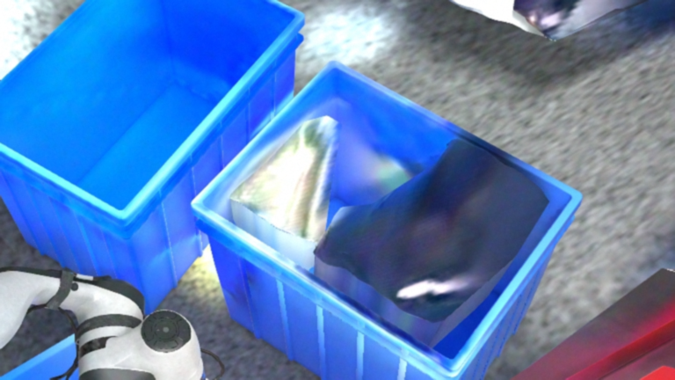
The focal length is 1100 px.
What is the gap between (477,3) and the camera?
3163 mm

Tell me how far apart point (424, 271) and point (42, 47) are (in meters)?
1.138

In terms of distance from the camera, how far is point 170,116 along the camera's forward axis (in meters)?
3.284

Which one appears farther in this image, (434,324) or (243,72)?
(243,72)

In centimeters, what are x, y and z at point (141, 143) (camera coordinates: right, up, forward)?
(-57.8, 13.6, 322.2)

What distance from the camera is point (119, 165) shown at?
10.410 feet

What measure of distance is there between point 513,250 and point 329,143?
51.6 centimetres

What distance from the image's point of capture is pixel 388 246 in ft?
7.795

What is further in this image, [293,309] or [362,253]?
[293,309]

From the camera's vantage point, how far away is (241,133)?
2850mm

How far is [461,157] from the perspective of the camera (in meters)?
2.549

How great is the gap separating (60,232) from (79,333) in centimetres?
120.6

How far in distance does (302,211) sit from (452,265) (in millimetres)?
370

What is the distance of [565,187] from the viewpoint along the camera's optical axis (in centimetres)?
250.8

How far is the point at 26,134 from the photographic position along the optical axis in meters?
2.837

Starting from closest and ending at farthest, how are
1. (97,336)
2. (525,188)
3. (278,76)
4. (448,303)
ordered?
(97,336) → (448,303) → (525,188) → (278,76)

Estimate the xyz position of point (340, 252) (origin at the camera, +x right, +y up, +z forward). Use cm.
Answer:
(0.7, -13.7, 238.9)

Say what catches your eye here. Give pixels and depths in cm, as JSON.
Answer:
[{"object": "dark clothes", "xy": [396, 244], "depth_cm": 238.5}]
